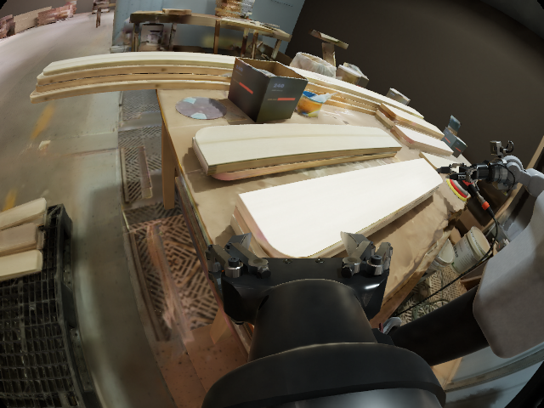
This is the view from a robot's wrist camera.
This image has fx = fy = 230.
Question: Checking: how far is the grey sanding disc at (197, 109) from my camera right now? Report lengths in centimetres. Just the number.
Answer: 46.4

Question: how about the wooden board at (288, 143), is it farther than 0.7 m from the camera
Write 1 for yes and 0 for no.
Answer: 0

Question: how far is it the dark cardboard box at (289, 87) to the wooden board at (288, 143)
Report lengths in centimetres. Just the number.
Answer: 16.8

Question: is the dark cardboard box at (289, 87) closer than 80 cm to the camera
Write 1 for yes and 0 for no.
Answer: 1

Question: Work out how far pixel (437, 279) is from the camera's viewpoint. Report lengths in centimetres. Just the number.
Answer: 142.1

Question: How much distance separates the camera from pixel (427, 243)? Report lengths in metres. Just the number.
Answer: 0.406

